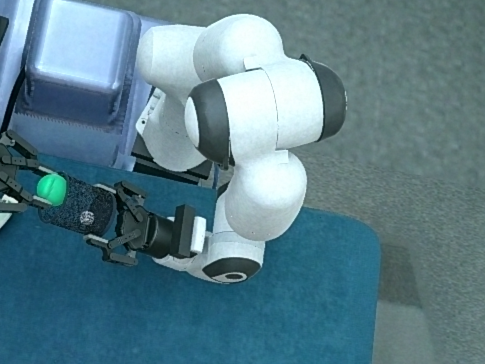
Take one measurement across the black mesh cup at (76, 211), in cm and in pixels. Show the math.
Physical span ≈ 8.2 cm
Edge pixels: (69, 229), (89, 184)
Span in the image = √((89 - 69)² + (229 - 184)²) = 49 px
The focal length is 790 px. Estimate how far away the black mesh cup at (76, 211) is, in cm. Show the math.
Depth = focal length × physical span / span in the image = 790 × 8.2 / 49 = 132.2 cm
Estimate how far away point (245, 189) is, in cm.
107.2
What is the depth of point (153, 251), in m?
1.381
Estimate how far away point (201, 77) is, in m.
1.210
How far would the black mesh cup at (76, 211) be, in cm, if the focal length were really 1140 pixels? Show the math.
Depth = focal length × physical span / span in the image = 1140 × 8.2 / 49 = 190.8 cm
